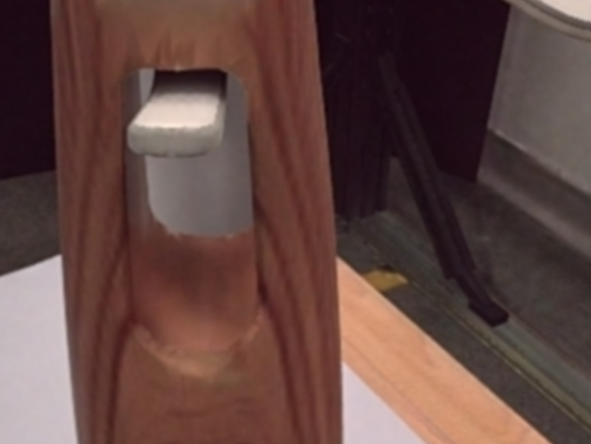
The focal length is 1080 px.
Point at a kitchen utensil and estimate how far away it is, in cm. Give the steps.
Pixel: (240, 395)
Opposite edges: (68, 350), (340, 336)
Span in the image = sqrt((340 - 68)**2 + (350 - 336)**2) = 272 px
Actual span ~ 2.1 cm
Depth = focal length * actual span / span in the image = 1080 * 2.1 / 272 = 8.3 cm
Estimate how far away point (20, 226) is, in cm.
184.4
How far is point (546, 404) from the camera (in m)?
1.543
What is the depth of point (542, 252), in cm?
183.5
